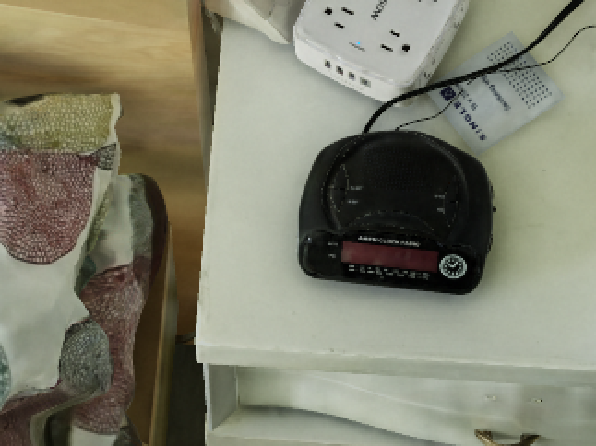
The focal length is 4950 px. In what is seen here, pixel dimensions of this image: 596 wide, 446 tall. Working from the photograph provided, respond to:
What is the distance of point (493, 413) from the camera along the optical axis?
3.620 meters

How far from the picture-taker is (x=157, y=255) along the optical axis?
3.726 m

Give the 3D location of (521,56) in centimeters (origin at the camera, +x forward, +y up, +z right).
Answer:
(356.1, 12.0, 16.0)

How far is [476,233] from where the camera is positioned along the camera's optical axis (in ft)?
11.507

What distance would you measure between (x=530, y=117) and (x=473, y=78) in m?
0.057

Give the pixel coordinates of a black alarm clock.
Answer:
(430, 188)

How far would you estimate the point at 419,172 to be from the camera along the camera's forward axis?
351.7 centimetres

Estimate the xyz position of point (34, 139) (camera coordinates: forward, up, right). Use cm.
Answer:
(362.3, 6.1, -19.3)

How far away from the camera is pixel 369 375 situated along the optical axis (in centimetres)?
359.9

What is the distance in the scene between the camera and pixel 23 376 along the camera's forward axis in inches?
142.23

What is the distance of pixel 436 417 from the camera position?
11.958 feet

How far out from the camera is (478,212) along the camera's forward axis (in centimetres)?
351.1
